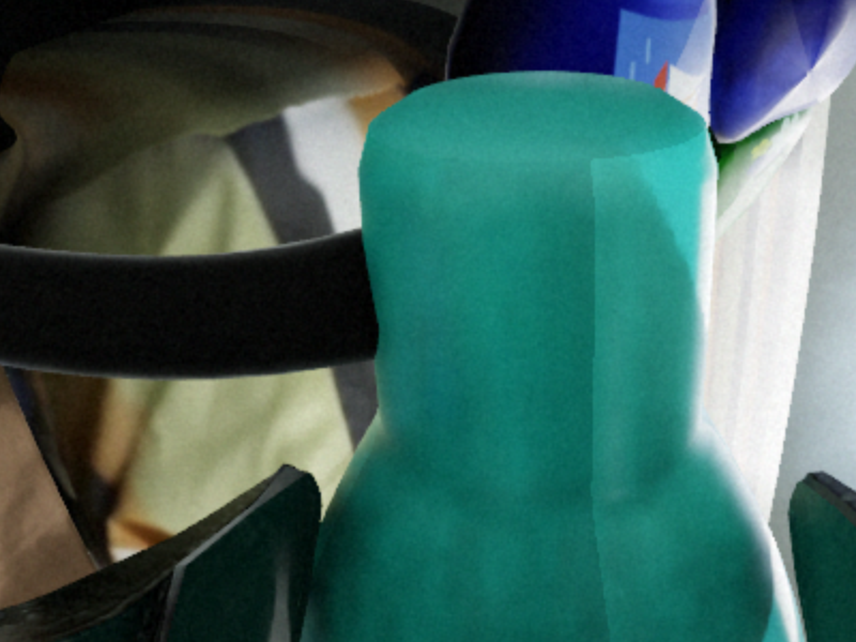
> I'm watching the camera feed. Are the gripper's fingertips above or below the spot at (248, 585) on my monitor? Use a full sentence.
The gripper's fingertips appear above the spot at (248, 585) in the photo.
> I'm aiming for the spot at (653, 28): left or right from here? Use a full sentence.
From the hand's current position, the spot at (653, 28) is to the right.
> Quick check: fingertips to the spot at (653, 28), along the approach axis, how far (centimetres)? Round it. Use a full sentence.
The fingertips would come level with the spot at (653, 28) after a forward move of 31cm.
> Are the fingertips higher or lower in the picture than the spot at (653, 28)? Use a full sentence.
In the picture, the fingertips appear lower than the spot at (653, 28).
